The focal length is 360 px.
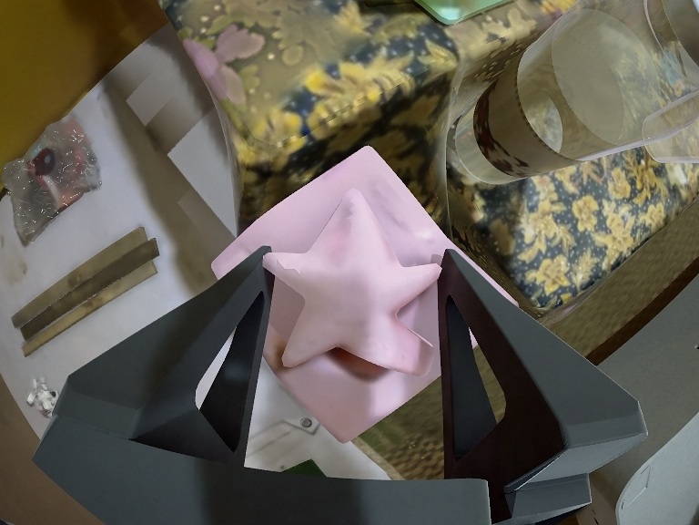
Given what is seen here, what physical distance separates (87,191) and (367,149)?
1.771 ft

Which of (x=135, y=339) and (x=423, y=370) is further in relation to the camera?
(x=423, y=370)

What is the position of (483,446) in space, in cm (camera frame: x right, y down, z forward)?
(2.9, 4.0, 6.9)

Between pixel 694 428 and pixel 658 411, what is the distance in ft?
0.168

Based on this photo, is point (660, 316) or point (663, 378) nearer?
point (663, 378)

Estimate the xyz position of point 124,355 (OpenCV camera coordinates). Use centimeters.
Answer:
(-4.1, 1.7, 5.6)

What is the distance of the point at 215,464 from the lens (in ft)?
0.133

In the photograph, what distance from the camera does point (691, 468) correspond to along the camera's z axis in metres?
0.232

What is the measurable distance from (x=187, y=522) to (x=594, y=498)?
47.5 centimetres

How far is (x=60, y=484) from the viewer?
35mm

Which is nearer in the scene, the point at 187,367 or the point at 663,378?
the point at 187,367

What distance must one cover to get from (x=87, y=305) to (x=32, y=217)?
191 mm

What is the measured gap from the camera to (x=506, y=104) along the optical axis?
16.5 centimetres

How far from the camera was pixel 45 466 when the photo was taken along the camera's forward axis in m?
0.036

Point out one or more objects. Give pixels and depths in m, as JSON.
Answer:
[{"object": "printed plastic container", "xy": [618, 74], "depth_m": 0.087}, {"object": "wooden slat", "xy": [122, 243], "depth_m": 0.452}, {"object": "plastic bag", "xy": [53, 151], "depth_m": 0.418}]

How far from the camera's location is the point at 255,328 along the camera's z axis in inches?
4.13

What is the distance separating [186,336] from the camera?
64 millimetres

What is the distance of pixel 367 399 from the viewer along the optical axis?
0.422ft
